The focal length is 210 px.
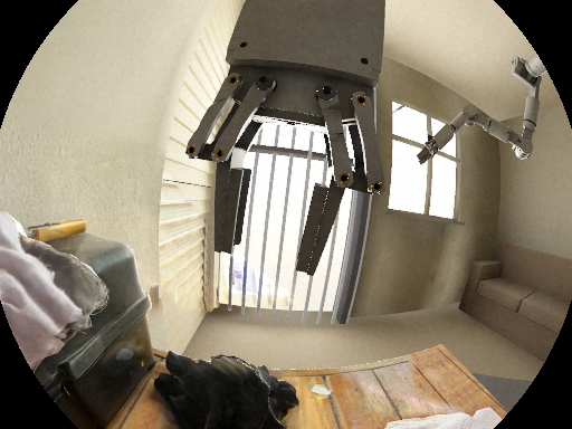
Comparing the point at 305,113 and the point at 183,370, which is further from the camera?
the point at 183,370

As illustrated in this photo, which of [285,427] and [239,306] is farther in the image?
[239,306]

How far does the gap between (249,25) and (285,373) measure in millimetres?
362

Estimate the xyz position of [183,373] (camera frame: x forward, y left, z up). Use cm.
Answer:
(16.3, 11.6, -18.1)

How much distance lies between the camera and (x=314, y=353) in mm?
1092

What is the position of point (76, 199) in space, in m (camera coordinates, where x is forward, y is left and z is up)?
(0.232, 0.378, 0.027)

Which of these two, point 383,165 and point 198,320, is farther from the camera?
point 383,165

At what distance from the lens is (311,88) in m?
0.100

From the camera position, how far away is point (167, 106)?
1.661 ft

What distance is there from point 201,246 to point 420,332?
184.4 centimetres

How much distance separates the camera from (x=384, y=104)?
1.446m

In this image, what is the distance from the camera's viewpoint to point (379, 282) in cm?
156.5

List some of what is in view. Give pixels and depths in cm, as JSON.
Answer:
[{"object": "yellow screwdriver", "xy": [75, 225], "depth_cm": 15.2}]

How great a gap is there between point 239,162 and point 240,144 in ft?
0.051

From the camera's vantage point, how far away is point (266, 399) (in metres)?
0.153

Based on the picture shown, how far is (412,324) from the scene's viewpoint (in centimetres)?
139.1

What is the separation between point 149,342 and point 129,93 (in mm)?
498

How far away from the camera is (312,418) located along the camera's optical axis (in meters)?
0.148
